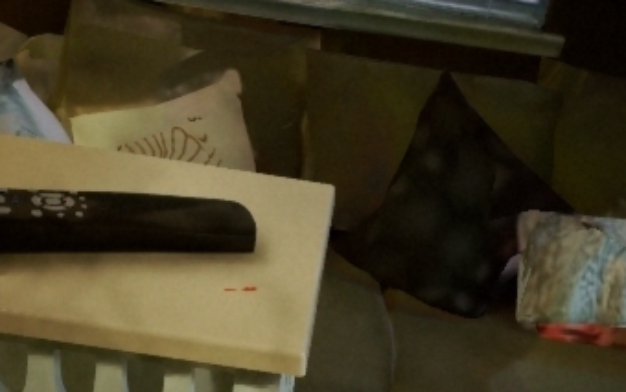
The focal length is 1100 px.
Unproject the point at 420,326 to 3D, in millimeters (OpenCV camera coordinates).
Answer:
(220, 267, 2223)

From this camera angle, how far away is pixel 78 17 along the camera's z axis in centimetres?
255.4

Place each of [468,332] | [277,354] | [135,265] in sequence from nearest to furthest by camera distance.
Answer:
[277,354]
[135,265]
[468,332]

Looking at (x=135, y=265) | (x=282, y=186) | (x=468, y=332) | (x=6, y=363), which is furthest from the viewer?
(x=468, y=332)

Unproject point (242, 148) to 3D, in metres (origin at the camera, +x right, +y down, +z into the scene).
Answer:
(-0.155, -0.105, 2.435)

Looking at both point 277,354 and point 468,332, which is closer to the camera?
point 277,354

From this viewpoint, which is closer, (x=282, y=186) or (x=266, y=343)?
(x=266, y=343)

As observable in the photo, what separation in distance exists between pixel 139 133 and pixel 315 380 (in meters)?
0.653

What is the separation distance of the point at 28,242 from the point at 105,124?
165.8 cm

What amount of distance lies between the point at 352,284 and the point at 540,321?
40.5 cm

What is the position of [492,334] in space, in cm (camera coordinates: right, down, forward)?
(36.6, 28.1, 221.1)

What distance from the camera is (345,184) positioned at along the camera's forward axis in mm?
2440

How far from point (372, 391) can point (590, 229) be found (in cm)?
61.4

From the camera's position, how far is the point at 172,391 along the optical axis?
2.069 feet

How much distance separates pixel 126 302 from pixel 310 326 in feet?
0.339

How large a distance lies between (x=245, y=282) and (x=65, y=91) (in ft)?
6.423

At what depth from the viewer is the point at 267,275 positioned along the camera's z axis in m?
0.671

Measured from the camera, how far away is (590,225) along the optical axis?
2.274 m

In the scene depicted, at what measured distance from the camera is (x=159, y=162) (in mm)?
822

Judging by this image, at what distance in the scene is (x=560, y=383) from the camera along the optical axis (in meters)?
2.083

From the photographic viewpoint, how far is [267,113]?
251.7cm

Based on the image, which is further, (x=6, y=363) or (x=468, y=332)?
(x=468, y=332)

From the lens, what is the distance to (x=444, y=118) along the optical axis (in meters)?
2.393
